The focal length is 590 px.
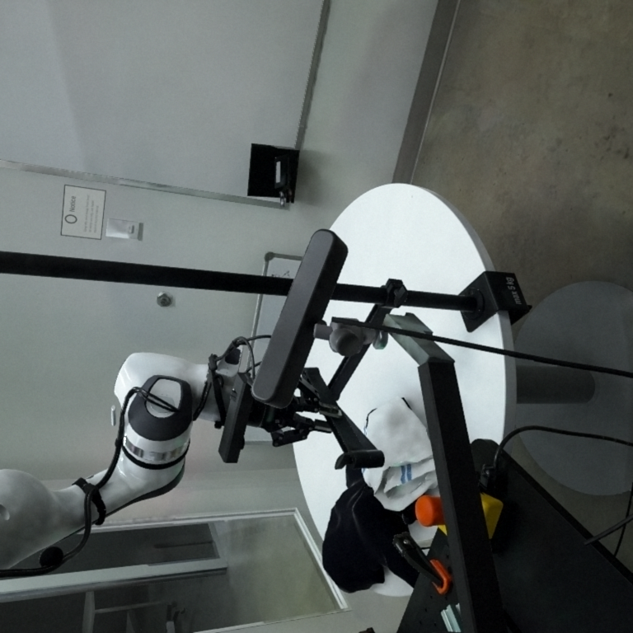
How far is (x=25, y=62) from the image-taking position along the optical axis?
1848 millimetres

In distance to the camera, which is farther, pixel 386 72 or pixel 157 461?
pixel 386 72

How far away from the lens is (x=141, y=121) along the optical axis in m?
2.037

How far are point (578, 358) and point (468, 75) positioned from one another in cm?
117.8

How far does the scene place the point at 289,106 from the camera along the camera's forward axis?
86.83 inches

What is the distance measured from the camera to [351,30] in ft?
7.168

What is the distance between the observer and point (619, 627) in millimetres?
593

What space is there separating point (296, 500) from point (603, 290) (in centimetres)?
163.1

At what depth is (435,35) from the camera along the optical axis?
90.81 inches

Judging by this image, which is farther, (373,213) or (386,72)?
(386,72)

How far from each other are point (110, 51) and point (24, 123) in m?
0.363

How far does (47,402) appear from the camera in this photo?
2302 millimetres

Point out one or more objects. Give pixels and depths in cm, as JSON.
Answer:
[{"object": "black stand", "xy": [32, 267], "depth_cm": 71.2}]

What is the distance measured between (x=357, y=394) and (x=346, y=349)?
852mm

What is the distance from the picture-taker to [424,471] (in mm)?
1040

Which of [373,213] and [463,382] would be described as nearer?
[463,382]

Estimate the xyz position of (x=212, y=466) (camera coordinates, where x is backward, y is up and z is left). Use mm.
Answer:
(-2707, -692, 480)

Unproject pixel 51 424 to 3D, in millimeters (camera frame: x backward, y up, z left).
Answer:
(-2342, -428, 1055)
